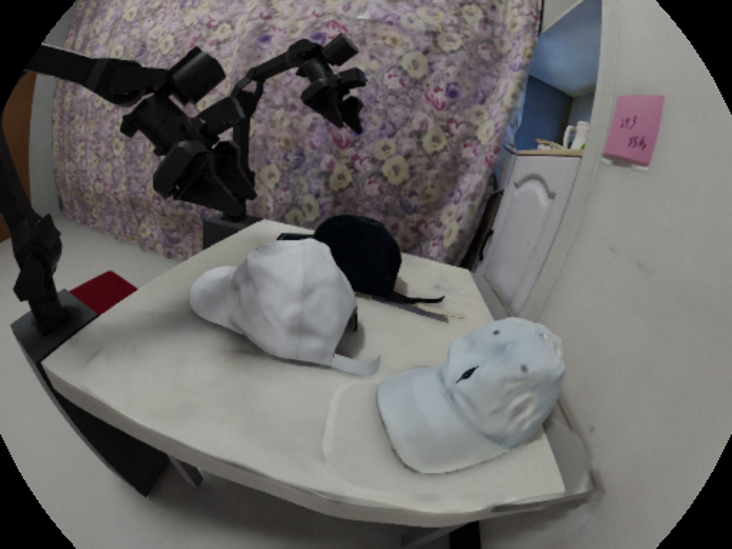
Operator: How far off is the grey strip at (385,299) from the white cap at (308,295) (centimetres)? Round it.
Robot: roughly 23 cm
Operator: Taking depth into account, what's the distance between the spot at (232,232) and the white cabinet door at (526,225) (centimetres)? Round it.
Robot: roughly 83 cm
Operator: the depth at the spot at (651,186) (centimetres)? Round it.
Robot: roughly 25 cm
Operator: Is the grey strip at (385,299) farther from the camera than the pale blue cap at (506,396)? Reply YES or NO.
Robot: YES
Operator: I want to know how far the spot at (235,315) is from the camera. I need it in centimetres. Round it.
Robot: roughly 33 cm
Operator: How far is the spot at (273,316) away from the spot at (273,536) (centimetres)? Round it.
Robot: roughly 57 cm
